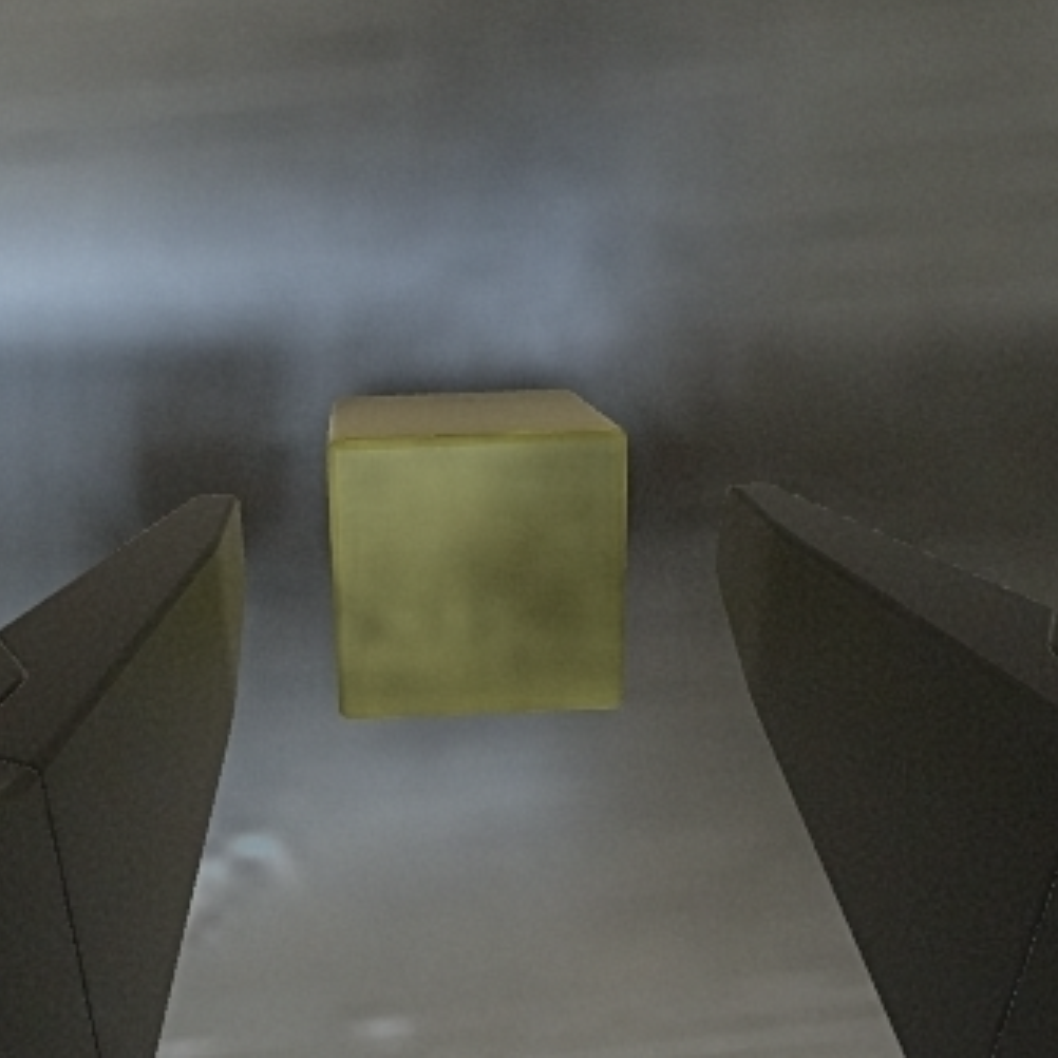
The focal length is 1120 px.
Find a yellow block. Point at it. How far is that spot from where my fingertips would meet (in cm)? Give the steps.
Where the fingertips would meet: at (480, 540), depth ≈ 11.2 cm
Yellow block: at (476, 486), depth ≈ 10.1 cm
Ahead = object depth - fingertip depth = 10.1 - 11.2 = -1.1 cm
Right of the fingertips ≈ -0.1 cm
Down from the fingertips ≈ -0.5 cm
Distance = sqrt(ahead^2 + right^2 + down^2) = sqrt((-1.1)^2 + (-0.1)^2 + (-0.5)^2) = 1.2 cm
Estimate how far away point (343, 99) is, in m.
0.119
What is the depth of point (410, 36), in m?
0.118
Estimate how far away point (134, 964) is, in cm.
7.7
